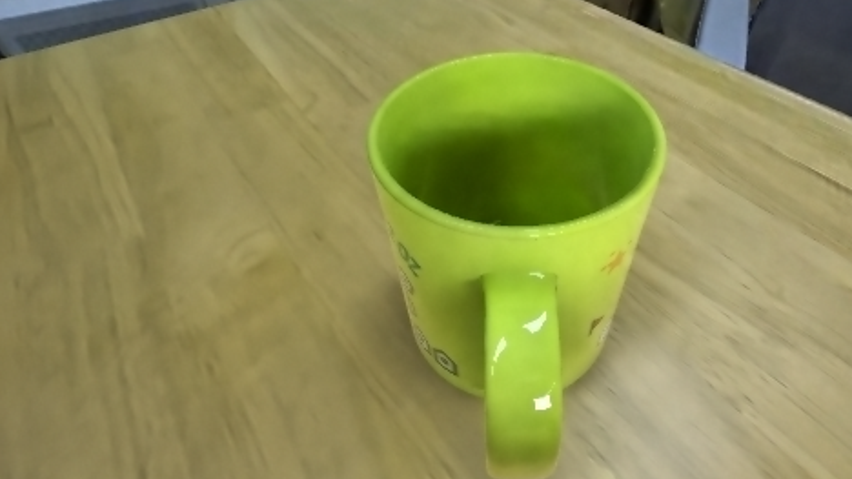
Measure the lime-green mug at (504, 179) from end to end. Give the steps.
Real size ≈ 12.1 cm
Opposite edges: (439, 375), (547, 54)
Size in pixels = √((547 - 439)² + (375 - 54)²) = 339 px
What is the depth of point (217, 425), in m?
0.168
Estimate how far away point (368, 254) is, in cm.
22.3
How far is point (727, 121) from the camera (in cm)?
29.8
